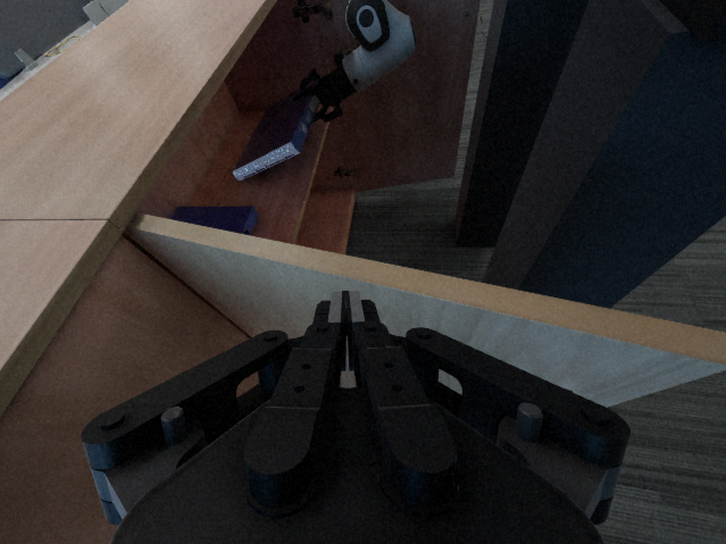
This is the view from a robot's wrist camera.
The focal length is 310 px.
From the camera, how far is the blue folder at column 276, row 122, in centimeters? About 88 centimeters.
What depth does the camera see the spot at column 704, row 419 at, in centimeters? About 90 centimeters.
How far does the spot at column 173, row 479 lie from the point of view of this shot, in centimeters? About 6 centimeters.
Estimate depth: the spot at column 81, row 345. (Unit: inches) About 10 inches.
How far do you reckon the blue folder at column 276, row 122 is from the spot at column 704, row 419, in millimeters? About 1399 millimeters.
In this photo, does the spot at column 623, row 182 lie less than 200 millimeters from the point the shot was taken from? No.
